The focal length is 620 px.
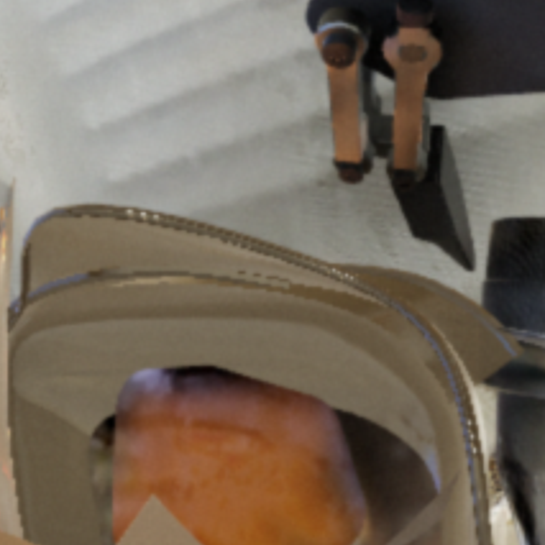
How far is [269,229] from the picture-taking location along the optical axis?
0.802ft

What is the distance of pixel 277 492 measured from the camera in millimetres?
192

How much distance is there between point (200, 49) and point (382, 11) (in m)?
0.12

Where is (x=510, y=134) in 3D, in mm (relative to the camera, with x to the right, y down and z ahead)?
(85, -50, 206)

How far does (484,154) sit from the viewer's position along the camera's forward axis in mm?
212

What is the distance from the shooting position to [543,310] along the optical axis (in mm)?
166

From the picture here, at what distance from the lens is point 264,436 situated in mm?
202

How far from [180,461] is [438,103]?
156 mm

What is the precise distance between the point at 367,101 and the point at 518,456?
111mm

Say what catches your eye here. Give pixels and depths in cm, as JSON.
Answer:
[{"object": "brown translucent container", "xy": [285, 533], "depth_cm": 18.5}]

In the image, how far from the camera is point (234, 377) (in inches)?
8.52

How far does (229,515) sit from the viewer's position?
195 mm

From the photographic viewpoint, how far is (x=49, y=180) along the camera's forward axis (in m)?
0.25

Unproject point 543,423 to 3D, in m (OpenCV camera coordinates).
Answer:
(0.078, 0.044, 0.164)
